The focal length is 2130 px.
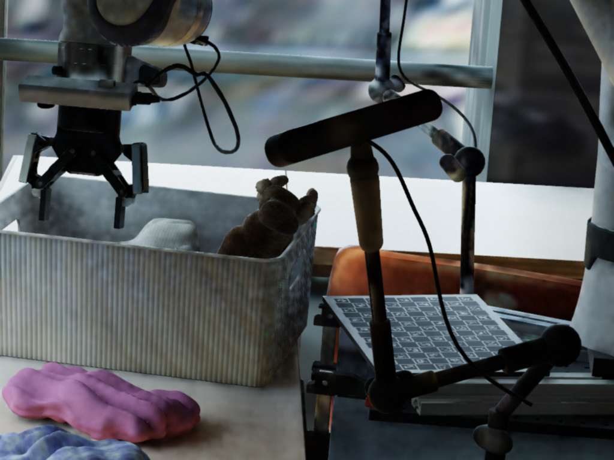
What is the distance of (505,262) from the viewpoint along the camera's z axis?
124.05 inches

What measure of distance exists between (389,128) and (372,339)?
0.682 ft

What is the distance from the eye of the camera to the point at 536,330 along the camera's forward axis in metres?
2.613

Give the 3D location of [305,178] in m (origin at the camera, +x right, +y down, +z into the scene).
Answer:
(-0.002, -0.085, 3.548)

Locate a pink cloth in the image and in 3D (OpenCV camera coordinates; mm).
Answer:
[59, 387], at (-273, 174, 2346)

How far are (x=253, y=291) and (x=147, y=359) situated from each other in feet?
0.519

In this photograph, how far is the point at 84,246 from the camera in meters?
2.494

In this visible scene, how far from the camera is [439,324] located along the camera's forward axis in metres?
2.557

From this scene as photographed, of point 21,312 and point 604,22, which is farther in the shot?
point 21,312

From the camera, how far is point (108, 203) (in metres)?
2.776

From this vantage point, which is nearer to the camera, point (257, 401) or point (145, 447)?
point (145, 447)

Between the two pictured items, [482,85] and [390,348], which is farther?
[482,85]

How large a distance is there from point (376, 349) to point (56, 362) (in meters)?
0.656

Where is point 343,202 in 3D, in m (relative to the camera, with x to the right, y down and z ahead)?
(0.059, -0.044, 3.405)

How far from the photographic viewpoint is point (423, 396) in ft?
7.809

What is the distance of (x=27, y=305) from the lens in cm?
253.1

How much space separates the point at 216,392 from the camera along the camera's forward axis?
2481 millimetres

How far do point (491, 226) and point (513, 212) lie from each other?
4.06 inches
